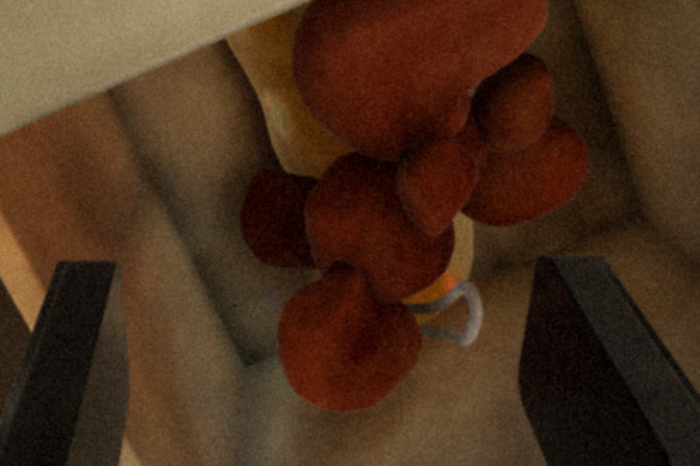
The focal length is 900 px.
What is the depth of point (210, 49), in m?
0.201
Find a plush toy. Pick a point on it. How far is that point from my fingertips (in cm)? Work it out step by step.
Where the fingertips would meet: at (325, 311), depth ≈ 11.7 cm
Plush toy: at (406, 24), depth ≈ 13.7 cm
Ahead = object depth - fingertip depth = 13.7 - 11.7 = 2.0 cm
Right of the fingertips ≈ 1.4 cm
Down from the fingertips ≈ -4.1 cm
Distance = √(ahead² + right² + down²) = √(2.0² + 1.4² + (-4.1)²) = 4.8 cm
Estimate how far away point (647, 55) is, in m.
0.163
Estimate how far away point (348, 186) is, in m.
0.155
